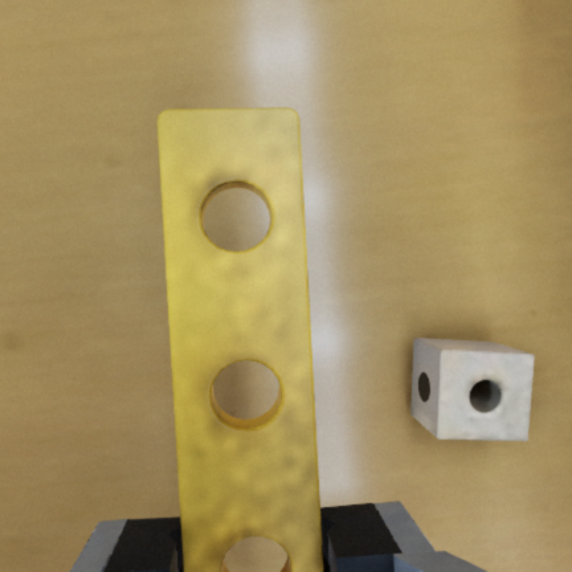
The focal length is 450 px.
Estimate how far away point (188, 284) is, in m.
0.07
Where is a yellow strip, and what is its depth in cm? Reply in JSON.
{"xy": [215, 448], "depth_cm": 7.5}
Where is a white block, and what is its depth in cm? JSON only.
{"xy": [489, 375], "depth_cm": 14.7}
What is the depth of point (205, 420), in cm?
7.5
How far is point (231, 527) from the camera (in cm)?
7.6
